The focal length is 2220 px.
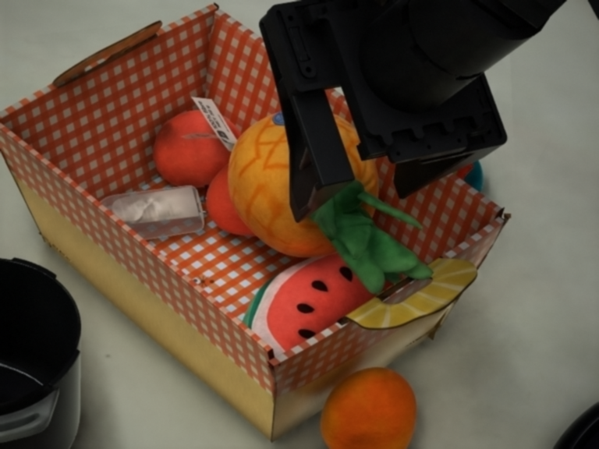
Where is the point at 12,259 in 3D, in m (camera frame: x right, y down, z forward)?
(-0.163, 0.020, 1.262)

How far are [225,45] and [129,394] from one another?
9.68 inches

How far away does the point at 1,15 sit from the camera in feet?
5.126

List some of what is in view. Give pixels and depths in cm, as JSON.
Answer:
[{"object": "orange fruit", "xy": [367, 411], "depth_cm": 124.4}]

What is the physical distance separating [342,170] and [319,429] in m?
0.187

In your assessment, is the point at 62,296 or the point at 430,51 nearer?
the point at 430,51

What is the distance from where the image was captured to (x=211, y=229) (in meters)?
1.398

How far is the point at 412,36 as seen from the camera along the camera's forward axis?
3.710ft

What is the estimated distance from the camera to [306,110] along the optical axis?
118.1cm

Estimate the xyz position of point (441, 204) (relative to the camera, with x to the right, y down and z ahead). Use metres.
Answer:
(0.084, -0.012, 1.314)

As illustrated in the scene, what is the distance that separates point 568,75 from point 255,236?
0.282m

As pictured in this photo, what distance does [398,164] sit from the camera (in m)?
1.277

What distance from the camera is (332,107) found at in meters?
1.360

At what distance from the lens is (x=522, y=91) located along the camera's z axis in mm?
1526

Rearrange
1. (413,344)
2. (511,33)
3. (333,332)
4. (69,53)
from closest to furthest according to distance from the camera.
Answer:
(511,33) → (333,332) → (413,344) → (69,53)

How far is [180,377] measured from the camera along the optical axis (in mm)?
1317

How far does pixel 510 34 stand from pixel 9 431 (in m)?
0.338

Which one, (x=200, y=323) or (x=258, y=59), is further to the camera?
(x=258, y=59)
